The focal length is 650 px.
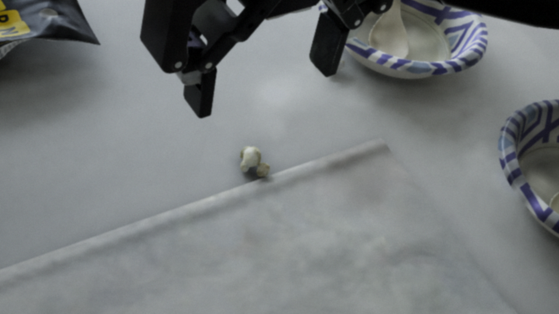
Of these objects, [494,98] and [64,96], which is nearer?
[64,96]

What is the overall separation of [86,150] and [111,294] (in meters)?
0.12

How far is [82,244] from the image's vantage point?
0.39m

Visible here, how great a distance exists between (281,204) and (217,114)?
0.09 meters

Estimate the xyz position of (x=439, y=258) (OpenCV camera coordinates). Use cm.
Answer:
(10.6, 6.7, 42.9)

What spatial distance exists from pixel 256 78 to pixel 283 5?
185mm

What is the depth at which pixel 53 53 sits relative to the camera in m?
0.50

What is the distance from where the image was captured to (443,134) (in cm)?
51.3

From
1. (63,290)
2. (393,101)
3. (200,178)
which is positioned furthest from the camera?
(393,101)

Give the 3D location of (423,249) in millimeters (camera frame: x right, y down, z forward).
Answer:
(96, 61, 432)

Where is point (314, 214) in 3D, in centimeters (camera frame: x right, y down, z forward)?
(2.3, 3.9, 43.6)

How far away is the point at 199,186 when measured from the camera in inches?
17.25

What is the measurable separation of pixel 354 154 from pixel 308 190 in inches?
2.06

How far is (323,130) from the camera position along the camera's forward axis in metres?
0.49

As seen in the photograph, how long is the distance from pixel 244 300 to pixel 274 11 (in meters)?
0.17

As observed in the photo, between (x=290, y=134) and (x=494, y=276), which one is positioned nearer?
(x=494, y=276)

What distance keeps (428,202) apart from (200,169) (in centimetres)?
16.2

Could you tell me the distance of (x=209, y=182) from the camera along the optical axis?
442 millimetres

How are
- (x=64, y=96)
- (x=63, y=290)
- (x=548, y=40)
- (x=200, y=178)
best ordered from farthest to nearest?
(x=548, y=40), (x=64, y=96), (x=200, y=178), (x=63, y=290)

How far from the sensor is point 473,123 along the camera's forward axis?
20.78 inches

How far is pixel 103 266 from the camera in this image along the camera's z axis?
384mm

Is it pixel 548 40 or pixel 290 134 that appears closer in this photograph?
pixel 290 134

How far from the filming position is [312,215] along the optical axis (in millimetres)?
435
